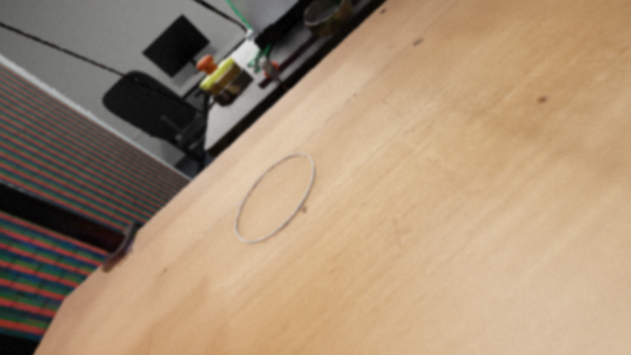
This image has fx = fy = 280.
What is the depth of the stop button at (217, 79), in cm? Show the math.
True span ≈ 8.9 cm
Edge pixels: (205, 92), (236, 62)
Span in the image = √((236 − 205)² + (92 − 62)²) = 43 px
Distance from the camera = focal length × true span ÷ span in the image = 280 × 8.9 ÷ 43 = 58.0 cm
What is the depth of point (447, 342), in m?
0.095
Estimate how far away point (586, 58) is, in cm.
13.1
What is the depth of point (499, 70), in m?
0.160
